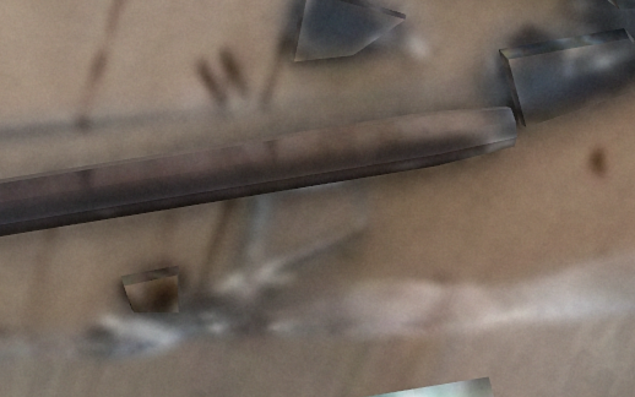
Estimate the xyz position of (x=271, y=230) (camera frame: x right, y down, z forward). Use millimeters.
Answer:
(-14, 10, 271)

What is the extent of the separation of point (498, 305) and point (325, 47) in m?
0.098

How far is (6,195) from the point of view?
0.789 feet

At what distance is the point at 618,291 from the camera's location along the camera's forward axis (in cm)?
27.9

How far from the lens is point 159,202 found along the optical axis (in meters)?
0.245

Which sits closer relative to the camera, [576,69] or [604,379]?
[576,69]

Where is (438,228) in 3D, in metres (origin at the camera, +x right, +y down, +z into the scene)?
(0.037, 0.009, 0.272)

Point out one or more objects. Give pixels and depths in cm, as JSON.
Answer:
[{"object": "long dark bar", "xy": [4, 197], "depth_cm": 24.0}, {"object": "dark rectangular fragment", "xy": [615, 68], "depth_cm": 25.2}]

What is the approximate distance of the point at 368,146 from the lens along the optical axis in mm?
246

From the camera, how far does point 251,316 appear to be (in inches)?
10.99

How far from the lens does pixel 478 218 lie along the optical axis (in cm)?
27.2

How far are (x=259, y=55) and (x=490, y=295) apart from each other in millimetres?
103

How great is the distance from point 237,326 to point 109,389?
46mm

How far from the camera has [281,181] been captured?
247 mm

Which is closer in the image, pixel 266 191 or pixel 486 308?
pixel 266 191

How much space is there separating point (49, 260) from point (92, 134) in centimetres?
4.2

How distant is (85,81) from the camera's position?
10.12 inches
